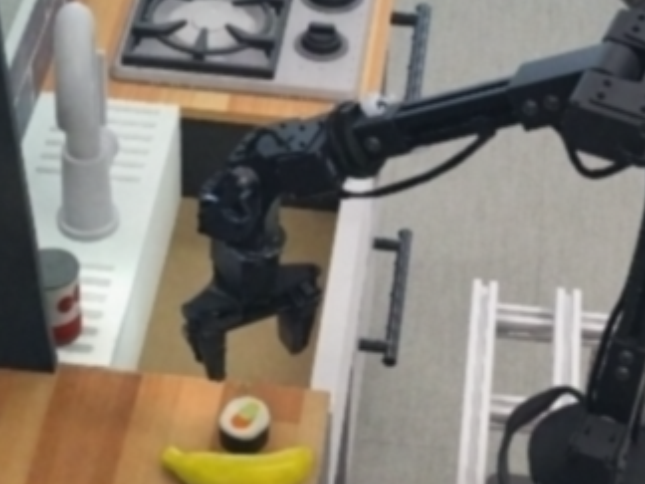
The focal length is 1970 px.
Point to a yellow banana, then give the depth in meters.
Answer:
(219, 475), 1.333 meters

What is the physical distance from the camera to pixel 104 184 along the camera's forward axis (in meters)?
1.523

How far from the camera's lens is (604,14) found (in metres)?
2.732

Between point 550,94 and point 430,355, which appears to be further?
point 430,355

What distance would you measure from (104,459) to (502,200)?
113.2cm

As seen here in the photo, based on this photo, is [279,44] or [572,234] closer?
[279,44]

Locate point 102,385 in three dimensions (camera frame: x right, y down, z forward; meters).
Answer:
(-0.159, 0.103, 1.427)

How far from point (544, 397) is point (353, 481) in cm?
85.1

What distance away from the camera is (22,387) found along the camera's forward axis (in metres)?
1.423

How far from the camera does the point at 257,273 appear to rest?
4.148ft

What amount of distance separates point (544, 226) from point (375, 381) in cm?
34.4

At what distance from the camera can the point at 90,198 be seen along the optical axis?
152.2cm

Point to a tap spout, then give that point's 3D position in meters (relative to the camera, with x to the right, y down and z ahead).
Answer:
(74, 18), at (-0.173, -0.156, 1.383)

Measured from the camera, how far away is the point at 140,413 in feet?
4.619

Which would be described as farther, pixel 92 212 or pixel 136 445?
pixel 92 212

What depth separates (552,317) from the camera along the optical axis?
153.7 cm

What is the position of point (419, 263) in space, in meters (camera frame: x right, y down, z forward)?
(0.114, 0.026, 2.330)

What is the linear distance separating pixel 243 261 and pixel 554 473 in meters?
0.237

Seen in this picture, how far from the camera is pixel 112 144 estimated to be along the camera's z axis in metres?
1.558
